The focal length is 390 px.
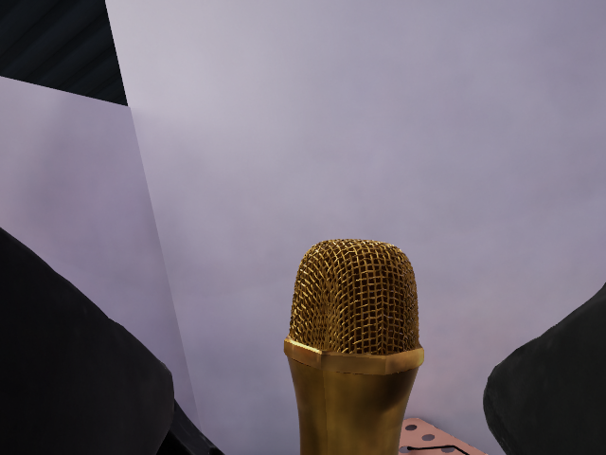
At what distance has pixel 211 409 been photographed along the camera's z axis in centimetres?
88.5

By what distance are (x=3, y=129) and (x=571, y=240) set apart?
0.95 m

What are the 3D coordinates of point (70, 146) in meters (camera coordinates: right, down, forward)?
(-0.476, -0.165, 0.814)

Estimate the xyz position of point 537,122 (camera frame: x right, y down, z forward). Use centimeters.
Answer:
(33.0, -14.7, 55.0)

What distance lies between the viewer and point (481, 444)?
60.6cm

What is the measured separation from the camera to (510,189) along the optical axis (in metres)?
0.57

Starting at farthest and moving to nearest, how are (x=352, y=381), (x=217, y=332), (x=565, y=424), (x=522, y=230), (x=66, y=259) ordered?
(x=217, y=332) → (x=66, y=259) → (x=522, y=230) → (x=352, y=381) → (x=565, y=424)

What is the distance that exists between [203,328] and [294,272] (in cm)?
27.8

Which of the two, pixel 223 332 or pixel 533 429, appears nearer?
pixel 533 429

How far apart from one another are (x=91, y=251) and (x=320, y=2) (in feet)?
2.13

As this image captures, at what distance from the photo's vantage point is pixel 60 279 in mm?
52

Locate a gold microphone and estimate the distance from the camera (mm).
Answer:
(376, 371), 120 mm

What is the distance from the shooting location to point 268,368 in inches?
31.75

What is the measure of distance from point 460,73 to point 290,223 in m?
0.39

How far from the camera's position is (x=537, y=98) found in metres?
0.55

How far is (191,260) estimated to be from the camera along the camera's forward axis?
894mm

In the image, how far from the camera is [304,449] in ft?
0.44

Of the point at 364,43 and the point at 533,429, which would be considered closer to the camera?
the point at 533,429
